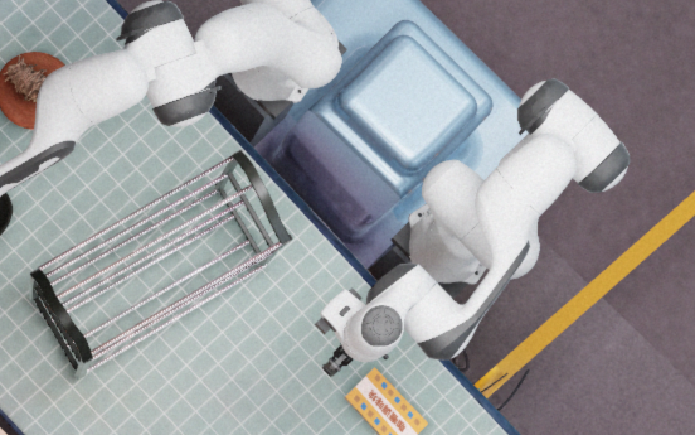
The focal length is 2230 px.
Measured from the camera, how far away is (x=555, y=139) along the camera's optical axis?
3748 mm

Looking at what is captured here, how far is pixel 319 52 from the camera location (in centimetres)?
403.9

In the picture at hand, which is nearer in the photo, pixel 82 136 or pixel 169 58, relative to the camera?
pixel 169 58

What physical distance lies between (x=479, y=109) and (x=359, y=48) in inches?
18.87

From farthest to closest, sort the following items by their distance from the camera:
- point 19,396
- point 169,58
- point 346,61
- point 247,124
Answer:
point 346,61 → point 247,124 → point 19,396 → point 169,58

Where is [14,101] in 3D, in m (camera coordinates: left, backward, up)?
(0.643, -4.341, 0.224)

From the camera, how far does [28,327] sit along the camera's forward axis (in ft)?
14.041

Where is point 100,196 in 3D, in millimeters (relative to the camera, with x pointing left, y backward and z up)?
(479, -4345, 41)

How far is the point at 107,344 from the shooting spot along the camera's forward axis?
3.954 meters

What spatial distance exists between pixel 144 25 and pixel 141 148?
0.605 m

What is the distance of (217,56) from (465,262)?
0.709 meters

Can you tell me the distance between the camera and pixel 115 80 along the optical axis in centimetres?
375.4

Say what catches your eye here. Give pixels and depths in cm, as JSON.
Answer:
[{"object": "shoe rack", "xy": [39, 288], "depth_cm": 410.8}, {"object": "reddish-brown disc", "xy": [14, 98], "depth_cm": 434.2}]

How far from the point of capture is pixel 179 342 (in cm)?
432.2

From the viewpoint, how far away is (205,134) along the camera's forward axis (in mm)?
4400

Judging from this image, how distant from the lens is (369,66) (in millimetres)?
4461

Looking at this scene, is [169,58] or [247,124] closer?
[169,58]

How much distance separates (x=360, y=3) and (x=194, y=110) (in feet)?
3.959
